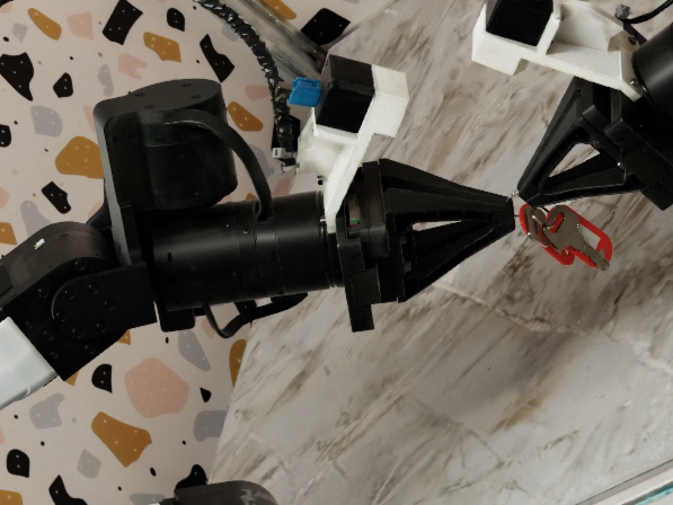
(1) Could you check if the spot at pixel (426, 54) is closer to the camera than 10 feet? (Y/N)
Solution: Y
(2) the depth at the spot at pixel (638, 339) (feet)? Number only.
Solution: 4
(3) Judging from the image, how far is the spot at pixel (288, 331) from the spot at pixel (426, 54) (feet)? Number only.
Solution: 1
